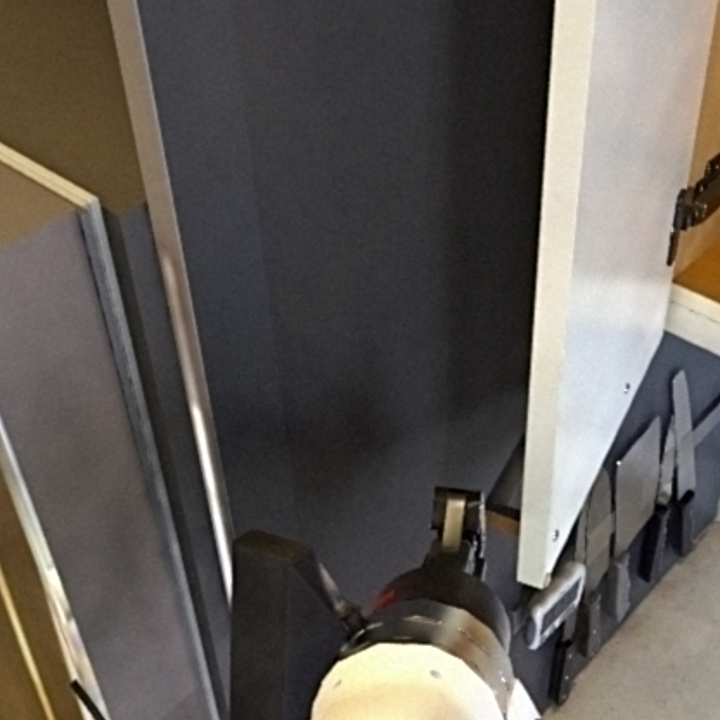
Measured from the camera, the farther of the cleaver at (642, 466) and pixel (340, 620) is the cleaver at (642, 466).
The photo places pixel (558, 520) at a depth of 0.770 m.
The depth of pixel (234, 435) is 0.629 m.
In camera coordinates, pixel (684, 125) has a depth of 0.802 m.
